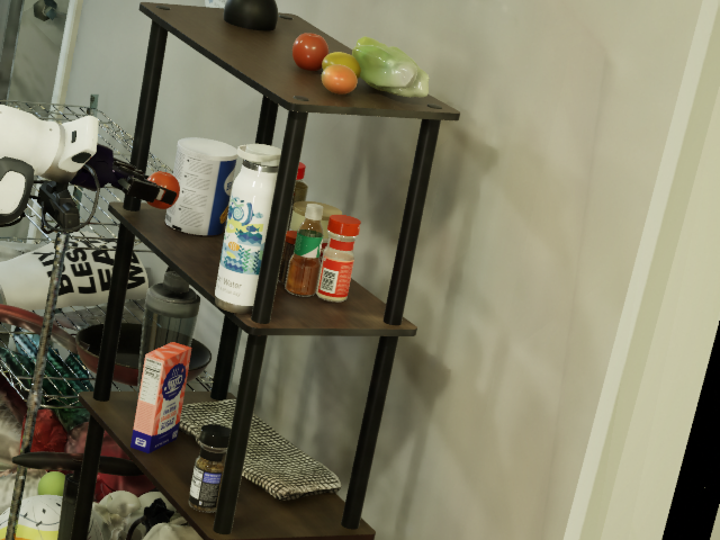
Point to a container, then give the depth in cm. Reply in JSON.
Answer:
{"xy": [216, 178], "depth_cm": 391.1}

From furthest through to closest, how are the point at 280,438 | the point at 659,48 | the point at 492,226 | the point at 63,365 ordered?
the point at 63,365 → the point at 280,438 → the point at 492,226 → the point at 659,48

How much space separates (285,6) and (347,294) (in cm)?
84.7

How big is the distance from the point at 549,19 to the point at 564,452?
0.66 metres

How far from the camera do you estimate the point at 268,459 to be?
395.5cm

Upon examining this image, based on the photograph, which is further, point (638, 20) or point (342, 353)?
point (342, 353)

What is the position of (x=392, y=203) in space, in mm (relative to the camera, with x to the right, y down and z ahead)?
(54, -113, 4002)

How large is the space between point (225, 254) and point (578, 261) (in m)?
0.53

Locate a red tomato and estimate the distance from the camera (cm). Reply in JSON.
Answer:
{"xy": [168, 180], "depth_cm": 379.7}

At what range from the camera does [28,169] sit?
3655 mm

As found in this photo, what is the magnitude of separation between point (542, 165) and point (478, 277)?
0.24 m

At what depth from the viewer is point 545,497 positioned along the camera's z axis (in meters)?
3.55

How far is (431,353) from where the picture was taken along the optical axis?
3.86 metres

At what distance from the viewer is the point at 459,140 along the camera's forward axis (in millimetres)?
3816

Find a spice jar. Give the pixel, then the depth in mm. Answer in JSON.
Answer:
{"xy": [334, 280], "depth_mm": 3717}

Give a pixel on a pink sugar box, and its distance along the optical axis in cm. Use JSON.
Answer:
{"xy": [161, 396], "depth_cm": 389.8}

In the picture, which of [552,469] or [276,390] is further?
[276,390]

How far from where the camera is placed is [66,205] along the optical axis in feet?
12.13

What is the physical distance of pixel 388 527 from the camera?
3.96 m

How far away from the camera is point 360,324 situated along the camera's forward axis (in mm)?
3647

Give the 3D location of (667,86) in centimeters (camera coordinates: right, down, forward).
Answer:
(43.1, -25.7, 332.2)
